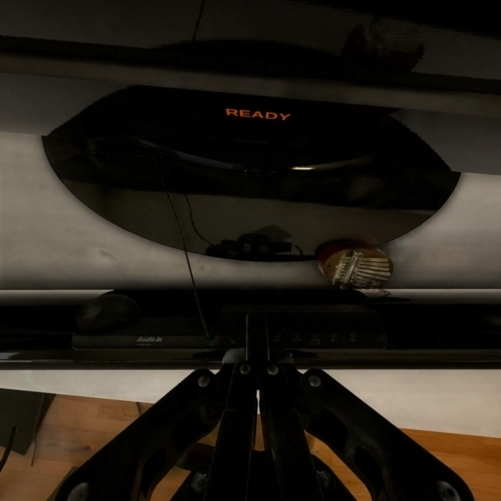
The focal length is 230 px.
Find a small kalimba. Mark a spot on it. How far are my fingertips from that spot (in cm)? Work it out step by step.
Where the fingertips would meet: pixel (256, 325), depth ~ 15.2 cm
Small kalimba: pixel (340, 265), depth ~ 20.8 cm
Ahead = object depth - fingertip depth = 20.8 - 15.2 = 5.6 cm
Right of the fingertips ~ 7.8 cm
Down from the fingertips ~ -3.6 cm
Straight-line distance = sqrt(ahead**2 + right**2 + down**2) = sqrt(5.6**2 + 7.8**2 + (-3.6)**2) = 10.3 cm
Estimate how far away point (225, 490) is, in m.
0.07
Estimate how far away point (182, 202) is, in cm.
22.1
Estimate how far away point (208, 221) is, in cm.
22.2
